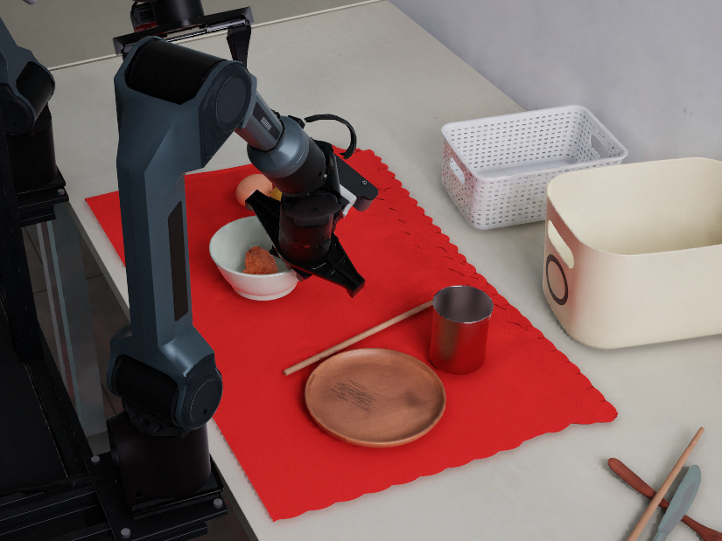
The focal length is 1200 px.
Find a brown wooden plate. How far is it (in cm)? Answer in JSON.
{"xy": [362, 389], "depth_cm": 131.7}
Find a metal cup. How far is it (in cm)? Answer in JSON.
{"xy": [462, 350], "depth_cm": 131.4}
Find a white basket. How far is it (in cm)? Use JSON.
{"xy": [473, 194], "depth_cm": 154.8}
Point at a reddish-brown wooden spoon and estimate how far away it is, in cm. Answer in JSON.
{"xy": [620, 469], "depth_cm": 121.4}
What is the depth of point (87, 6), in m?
2.132
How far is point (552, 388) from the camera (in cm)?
132.5
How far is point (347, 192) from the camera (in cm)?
130.6
